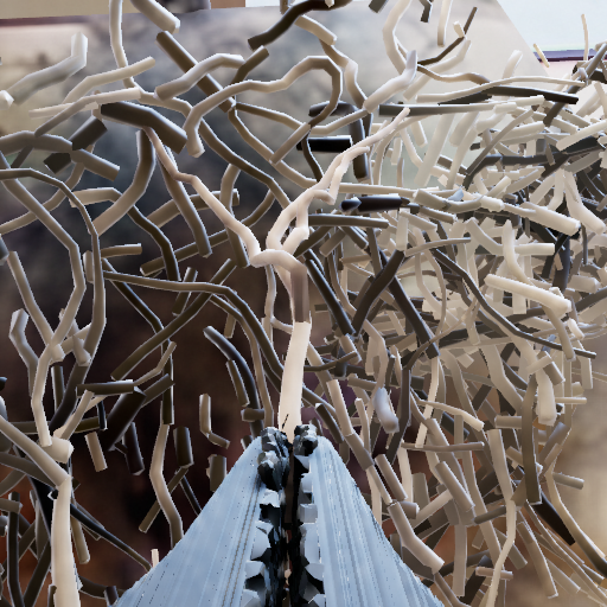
Euclidean the beige twig at (300, 296)–the point at (96, 96) (centimeters)	7.1
the beige twig at (300, 296) camera range (centimeters)	11.3
the point at (161, 244) to the point at (241, 165) straight line (centimeters)	3.4
distance between the point at (121, 296) and the point at (400, 368) (centimeters)	11.2
the point at (241, 165) camera depth (centimeters)	18.2
